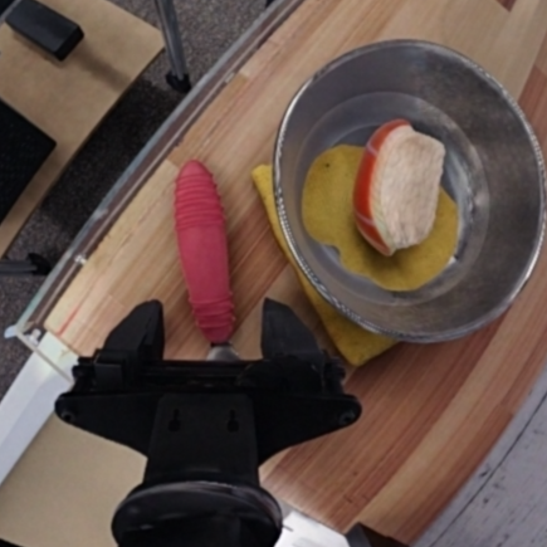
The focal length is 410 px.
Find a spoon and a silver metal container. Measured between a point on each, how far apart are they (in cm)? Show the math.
Spoon: at (203, 206), depth ≈ 18.1 cm
Silver metal container: at (474, 132), depth ≈ 16.4 cm
Gap across the image ≈ 13.2 cm
Depth gap = 18.1 - 16.4 = 1.7 cm
Total distance = √(gap across the image² + depth gap²) = √(13.2² + 1.7²) = 13.3 cm
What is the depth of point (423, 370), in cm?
18.8
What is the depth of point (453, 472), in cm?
18.4
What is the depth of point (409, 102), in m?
0.175
